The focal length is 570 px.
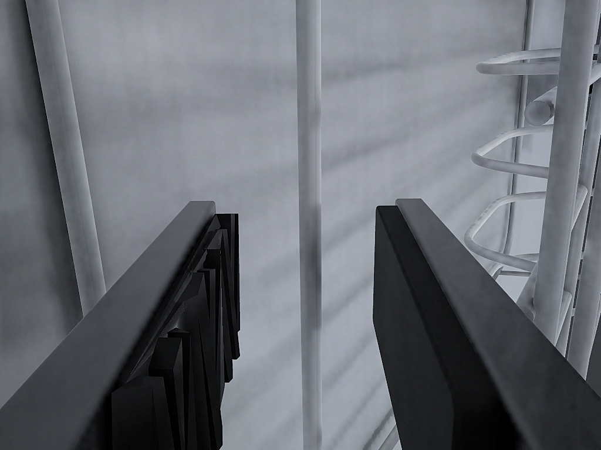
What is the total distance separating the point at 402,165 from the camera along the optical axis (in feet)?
0.80

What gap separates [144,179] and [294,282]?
2.87 inches

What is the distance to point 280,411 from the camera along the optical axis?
0.18m

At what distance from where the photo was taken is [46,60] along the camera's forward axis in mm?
88

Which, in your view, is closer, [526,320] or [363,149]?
[526,320]

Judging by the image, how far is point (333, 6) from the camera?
17.2 centimetres

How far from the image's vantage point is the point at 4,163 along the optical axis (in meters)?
0.09

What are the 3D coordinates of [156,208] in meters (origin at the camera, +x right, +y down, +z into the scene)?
(-0.030, -0.004, 0.120)

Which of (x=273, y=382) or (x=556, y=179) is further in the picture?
(x=273, y=382)

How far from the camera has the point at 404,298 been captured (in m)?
0.06

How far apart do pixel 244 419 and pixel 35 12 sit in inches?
4.70

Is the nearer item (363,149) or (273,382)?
(273,382)

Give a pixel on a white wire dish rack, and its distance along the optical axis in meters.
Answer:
(544, 293), 0.074 meters

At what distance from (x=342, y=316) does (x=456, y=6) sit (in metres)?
0.16

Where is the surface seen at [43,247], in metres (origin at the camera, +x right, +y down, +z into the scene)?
(-0.044, 0.004, 0.098)

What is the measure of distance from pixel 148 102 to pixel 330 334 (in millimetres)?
119

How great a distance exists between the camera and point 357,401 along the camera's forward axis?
23.8 cm

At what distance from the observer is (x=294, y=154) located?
0.542ft
